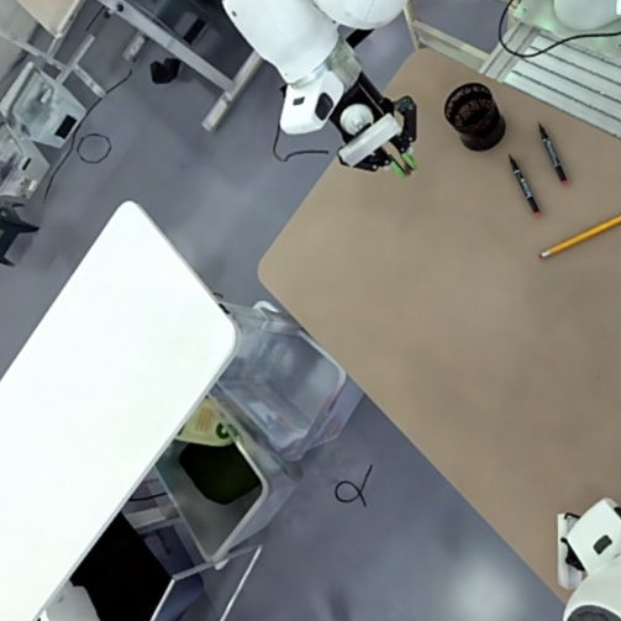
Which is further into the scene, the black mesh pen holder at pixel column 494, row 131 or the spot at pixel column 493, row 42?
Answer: the spot at pixel column 493, row 42
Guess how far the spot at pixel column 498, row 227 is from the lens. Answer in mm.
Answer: 847 millimeters
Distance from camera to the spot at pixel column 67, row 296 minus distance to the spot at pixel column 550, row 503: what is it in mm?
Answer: 720 millimeters
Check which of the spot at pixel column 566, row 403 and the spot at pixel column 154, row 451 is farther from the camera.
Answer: the spot at pixel column 154, row 451
